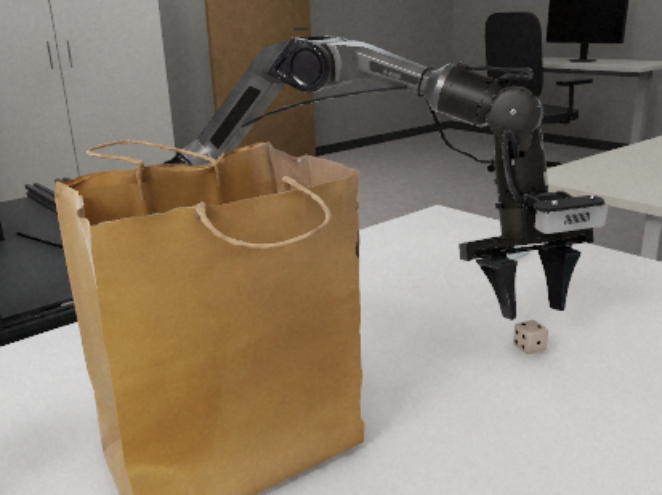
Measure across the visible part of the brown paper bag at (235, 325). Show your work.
True span ~ 24.1 cm
Edge pixels: (83, 354), (360, 302)
Apparent span = sqrt((360 - 83)**2 + (354 - 302)**2) = 282 px
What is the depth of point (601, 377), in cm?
68.5
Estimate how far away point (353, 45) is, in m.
0.760
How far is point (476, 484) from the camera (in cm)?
53.5
